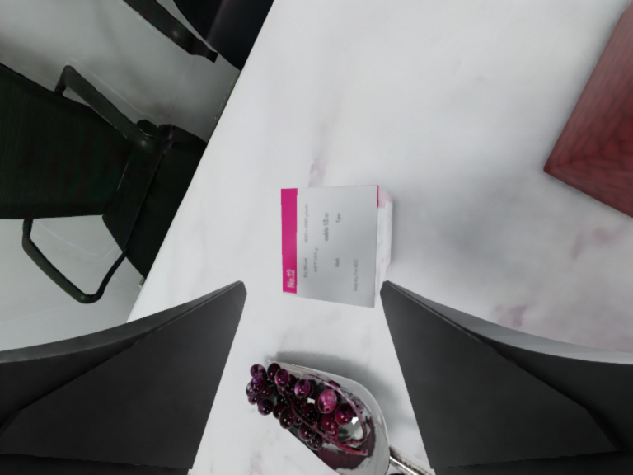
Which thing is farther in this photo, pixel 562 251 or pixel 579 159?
pixel 562 251

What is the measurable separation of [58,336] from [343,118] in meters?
1.594

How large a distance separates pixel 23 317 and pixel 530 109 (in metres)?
1.813

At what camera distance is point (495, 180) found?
8.44 inches

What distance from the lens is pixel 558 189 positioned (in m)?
0.199

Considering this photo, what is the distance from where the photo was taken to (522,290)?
0.711 ft

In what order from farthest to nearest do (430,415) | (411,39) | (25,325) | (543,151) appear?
(25,325) > (411,39) > (543,151) > (430,415)

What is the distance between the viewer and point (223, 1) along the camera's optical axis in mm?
616

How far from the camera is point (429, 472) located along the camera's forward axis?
0.213 meters

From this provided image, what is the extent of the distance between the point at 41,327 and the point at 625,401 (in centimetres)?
171.3

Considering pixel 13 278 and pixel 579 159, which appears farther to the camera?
pixel 13 278

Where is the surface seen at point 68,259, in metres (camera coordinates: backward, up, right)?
(-1.024, -0.099, -1.118)

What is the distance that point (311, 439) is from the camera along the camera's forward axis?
0.842 feet

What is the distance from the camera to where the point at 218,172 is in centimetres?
32.9

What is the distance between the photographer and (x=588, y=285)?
0.654 feet

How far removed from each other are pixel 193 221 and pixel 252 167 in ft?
0.450

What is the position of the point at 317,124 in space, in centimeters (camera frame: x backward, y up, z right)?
(-26.9, 13.3, 0.1)

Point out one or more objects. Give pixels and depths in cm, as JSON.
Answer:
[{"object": "white box", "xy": [326, 248], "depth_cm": 14.9}]
